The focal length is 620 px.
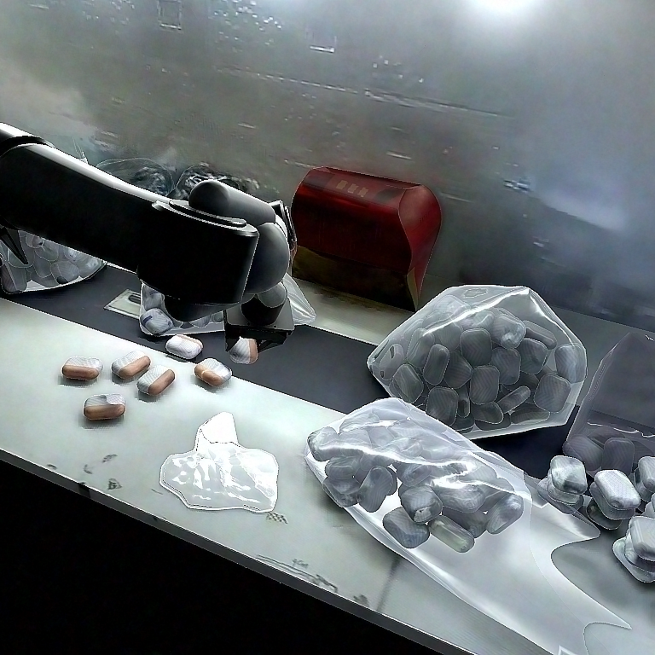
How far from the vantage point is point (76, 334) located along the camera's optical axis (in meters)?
1.128

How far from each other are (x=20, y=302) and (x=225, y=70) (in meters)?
0.650

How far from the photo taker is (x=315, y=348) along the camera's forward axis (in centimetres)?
114.8

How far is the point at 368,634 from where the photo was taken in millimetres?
1474

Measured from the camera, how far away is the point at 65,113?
1.575 metres

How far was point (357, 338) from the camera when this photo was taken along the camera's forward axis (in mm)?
1180

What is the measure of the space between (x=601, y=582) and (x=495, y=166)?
2.556 feet

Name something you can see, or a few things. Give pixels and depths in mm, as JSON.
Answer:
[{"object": "translucent bag", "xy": [463, 501], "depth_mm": 763}, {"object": "flat clear bag", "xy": [209, 472], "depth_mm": 880}]

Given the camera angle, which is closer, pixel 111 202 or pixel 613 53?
pixel 111 202

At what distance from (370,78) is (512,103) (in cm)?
28.3

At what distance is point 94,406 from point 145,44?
0.876m

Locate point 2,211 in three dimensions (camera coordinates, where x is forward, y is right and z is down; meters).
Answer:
(0.533, -0.281, -0.100)

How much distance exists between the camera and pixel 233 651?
142.0 centimetres

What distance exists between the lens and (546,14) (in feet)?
3.466

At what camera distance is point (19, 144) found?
0.543m

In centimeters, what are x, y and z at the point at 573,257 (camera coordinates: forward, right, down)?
(125.5, 50.2, -14.2)

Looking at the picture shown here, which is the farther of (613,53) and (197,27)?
(197,27)

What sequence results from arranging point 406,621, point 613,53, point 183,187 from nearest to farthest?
1. point 406,621
2. point 613,53
3. point 183,187
